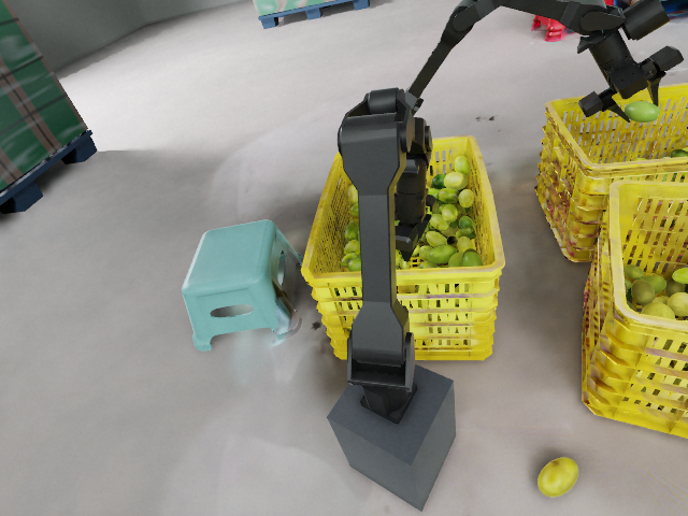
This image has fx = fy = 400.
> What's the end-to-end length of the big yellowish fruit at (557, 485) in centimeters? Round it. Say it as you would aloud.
Seven centimetres
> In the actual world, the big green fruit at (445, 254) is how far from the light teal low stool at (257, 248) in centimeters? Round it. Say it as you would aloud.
Forty-five centimetres
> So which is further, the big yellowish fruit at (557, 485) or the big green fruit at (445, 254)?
The big green fruit
